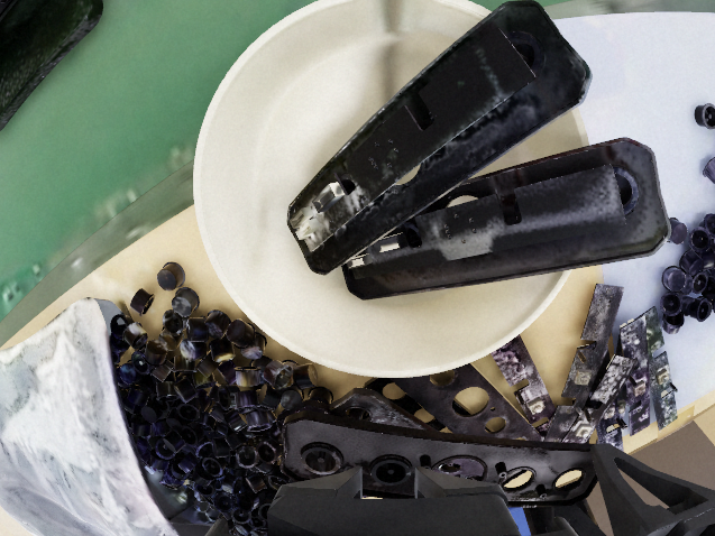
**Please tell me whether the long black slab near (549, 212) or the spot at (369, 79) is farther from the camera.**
the spot at (369, 79)

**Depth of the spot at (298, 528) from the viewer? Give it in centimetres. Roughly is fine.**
around 9 cm

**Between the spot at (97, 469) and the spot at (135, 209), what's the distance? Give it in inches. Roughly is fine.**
around 8 in

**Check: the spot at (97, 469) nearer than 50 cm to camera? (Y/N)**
Y

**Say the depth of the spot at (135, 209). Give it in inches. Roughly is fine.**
around 10 in

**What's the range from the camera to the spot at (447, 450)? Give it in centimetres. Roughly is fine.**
around 18 cm

